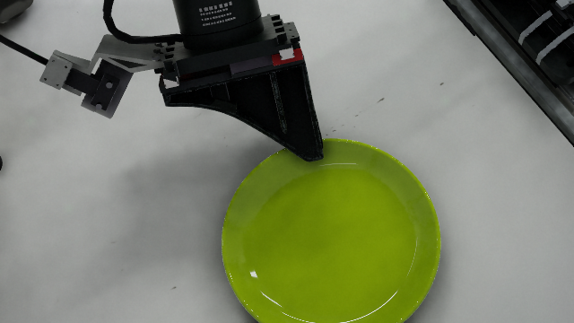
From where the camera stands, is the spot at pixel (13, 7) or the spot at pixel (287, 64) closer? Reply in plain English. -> The spot at pixel (287, 64) is nearer the lens.
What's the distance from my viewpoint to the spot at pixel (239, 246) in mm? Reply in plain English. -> It's 674 mm away.
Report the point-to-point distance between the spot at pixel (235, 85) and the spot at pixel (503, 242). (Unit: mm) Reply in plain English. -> About 221 mm.
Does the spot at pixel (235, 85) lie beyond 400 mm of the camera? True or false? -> true
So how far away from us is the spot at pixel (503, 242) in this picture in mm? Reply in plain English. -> That's 680 mm.
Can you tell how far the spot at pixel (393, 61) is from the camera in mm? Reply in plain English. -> 748 mm or so.
